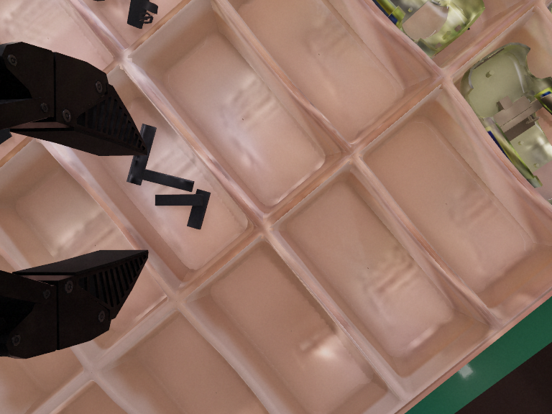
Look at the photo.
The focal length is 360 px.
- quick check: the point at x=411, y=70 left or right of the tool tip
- Easy: right.
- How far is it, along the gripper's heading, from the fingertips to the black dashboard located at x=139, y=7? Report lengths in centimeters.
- Estimated 8.1 cm.
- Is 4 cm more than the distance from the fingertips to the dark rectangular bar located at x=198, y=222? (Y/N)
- N
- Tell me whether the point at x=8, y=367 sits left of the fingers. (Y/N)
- Y
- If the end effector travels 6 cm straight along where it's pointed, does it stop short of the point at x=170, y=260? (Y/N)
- Y
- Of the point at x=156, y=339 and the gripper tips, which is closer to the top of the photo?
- The gripper tips are closer to the top edge than the point at x=156, y=339.
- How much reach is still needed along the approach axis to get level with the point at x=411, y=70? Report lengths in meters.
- That'd be 0.064 m.
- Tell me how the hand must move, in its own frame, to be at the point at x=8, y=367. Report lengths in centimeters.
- It's 13.2 cm left, 13.0 cm down and 7.8 cm forward in the gripper's frame.
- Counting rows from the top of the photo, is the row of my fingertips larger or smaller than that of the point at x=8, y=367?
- The row number is smaller for the fingertips.
